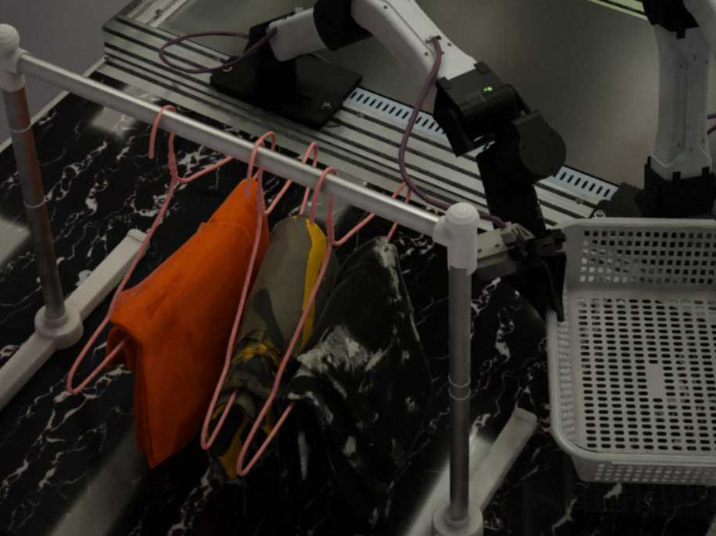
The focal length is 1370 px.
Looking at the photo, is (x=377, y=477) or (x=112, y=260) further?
(x=112, y=260)

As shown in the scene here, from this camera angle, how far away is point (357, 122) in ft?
6.62

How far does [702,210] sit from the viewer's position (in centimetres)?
173.1

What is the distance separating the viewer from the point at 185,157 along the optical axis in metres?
1.97

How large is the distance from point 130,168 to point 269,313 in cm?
59.7

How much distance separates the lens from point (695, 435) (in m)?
1.56

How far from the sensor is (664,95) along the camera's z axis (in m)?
1.68

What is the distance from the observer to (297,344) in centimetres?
144.9

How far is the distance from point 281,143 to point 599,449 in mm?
700

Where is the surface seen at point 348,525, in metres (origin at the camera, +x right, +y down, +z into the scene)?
(-0.011, 0.291, 1.552)

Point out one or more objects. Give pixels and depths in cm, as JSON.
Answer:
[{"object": "white plastic basket", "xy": [566, 353], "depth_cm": 160.2}, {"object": "pink hanger", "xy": [330, 235], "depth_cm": 131.7}]

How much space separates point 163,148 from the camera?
6.492 ft

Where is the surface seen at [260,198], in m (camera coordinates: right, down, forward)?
(-0.095, -0.068, 1.340)

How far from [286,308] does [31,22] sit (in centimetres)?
74.3

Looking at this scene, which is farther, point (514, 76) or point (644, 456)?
point (514, 76)

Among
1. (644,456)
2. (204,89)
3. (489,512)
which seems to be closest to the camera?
(644,456)

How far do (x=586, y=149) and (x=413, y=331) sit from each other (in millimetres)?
594

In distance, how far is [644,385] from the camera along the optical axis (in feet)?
5.27
